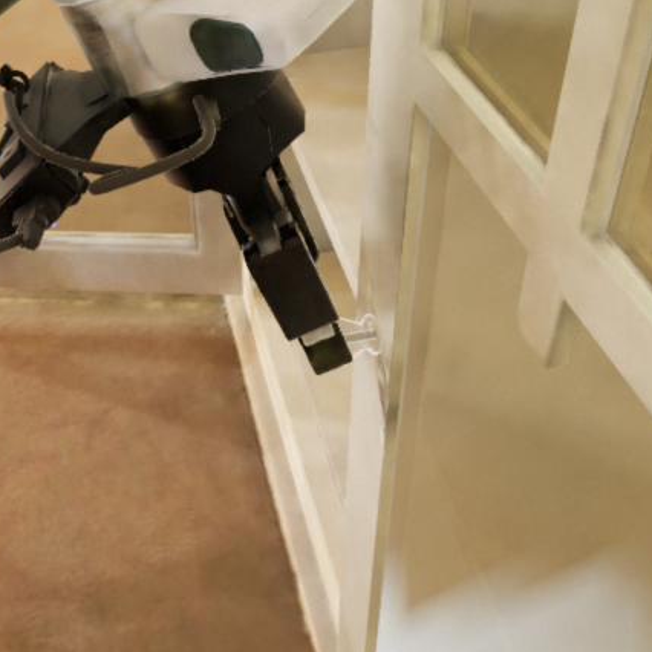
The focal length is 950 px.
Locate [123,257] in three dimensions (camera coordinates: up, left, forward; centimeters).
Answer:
(8.6, 25.6, 116.8)

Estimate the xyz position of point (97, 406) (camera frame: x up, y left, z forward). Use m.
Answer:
(-0.101, 0.290, 1.181)

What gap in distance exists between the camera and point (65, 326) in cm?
128.7

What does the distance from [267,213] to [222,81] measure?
0.065m

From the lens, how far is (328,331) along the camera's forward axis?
472 millimetres

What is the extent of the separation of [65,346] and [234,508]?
35.6cm

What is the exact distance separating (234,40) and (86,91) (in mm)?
102

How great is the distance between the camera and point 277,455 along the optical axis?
1126 mm

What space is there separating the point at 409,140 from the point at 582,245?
0.468ft

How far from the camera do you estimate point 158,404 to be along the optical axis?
1.186m

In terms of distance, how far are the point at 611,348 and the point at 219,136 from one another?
0.196m

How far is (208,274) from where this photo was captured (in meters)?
1.183

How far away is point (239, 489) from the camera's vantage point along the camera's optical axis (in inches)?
43.12

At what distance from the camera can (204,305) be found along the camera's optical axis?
4.343ft

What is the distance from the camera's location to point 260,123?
1.372 ft

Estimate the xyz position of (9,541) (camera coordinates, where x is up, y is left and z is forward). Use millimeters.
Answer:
(-238, 351, 1033)

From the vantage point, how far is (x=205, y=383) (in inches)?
47.81
